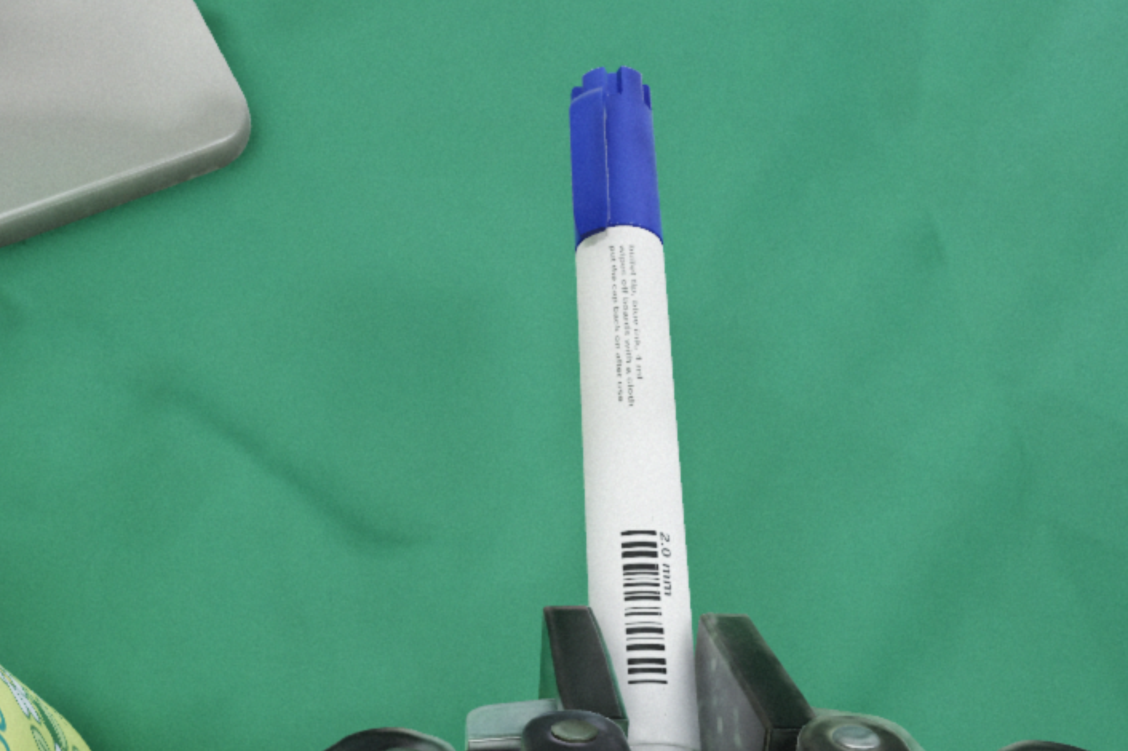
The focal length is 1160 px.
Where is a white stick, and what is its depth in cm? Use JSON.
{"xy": [649, 667], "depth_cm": 16.2}
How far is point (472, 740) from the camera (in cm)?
13.2
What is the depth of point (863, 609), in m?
0.254
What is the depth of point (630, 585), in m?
0.168
